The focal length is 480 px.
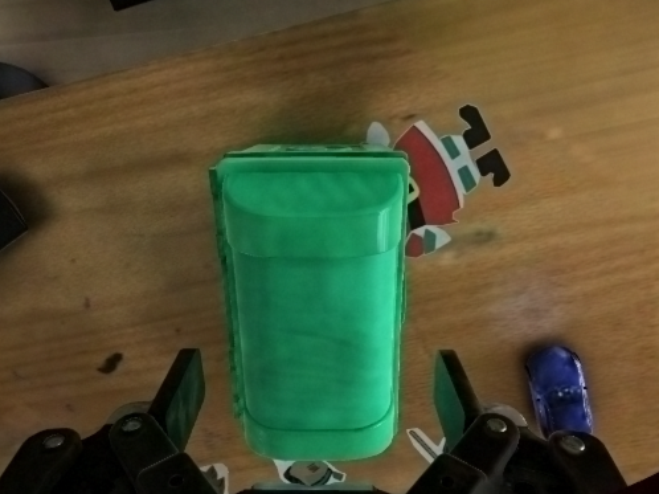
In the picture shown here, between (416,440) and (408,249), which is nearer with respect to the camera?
(408,249)

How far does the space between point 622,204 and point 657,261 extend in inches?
1.74

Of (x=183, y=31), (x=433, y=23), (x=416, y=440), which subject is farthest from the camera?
(x=183, y=31)

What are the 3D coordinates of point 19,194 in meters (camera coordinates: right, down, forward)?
(-0.174, -0.029, 0.269)

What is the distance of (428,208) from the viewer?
0.269 metres

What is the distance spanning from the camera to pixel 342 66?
244mm

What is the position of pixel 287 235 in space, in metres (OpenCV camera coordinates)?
(-0.015, -0.004, 0.167)

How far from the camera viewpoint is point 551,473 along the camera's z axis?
12.0 centimetres

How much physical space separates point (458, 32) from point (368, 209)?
128 millimetres

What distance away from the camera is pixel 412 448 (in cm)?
32.9

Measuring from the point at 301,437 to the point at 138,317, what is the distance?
14.8 centimetres

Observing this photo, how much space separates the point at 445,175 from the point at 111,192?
7.31 inches

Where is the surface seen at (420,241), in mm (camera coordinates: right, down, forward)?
(53, -3, 276)

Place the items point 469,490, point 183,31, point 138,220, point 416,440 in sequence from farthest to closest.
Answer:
1. point 183,31
2. point 416,440
3. point 138,220
4. point 469,490

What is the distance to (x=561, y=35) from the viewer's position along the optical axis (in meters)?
0.238

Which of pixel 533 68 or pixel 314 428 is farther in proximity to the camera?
pixel 533 68

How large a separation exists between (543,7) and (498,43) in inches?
1.01

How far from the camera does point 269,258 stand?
0.567 feet

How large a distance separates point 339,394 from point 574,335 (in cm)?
18.2

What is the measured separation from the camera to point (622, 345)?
298mm

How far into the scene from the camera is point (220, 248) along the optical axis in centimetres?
21.0

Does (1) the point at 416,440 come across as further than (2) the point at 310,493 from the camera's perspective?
Yes

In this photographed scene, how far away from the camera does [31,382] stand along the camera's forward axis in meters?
0.312
